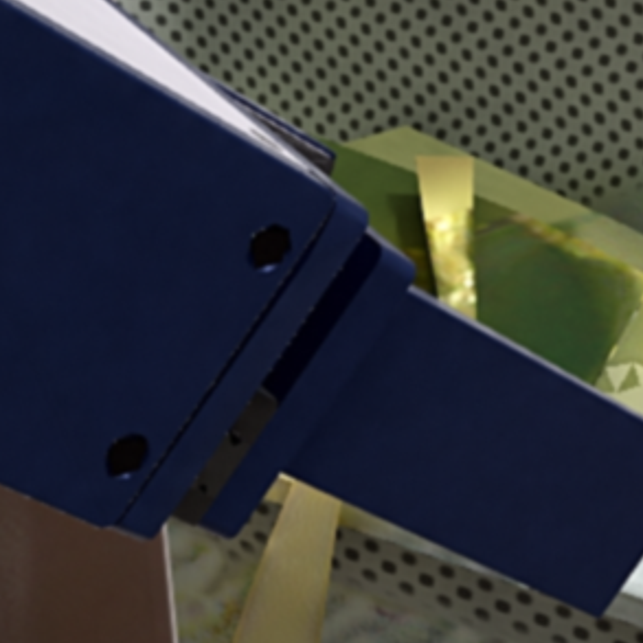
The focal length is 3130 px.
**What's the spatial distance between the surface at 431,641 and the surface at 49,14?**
509 mm

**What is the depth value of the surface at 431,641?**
803 mm

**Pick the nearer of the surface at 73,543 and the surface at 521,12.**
the surface at 73,543

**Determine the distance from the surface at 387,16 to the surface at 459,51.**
31 mm

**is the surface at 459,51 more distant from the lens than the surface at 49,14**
yes

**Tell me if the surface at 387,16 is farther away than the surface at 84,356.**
yes

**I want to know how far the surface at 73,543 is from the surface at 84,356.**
313 mm

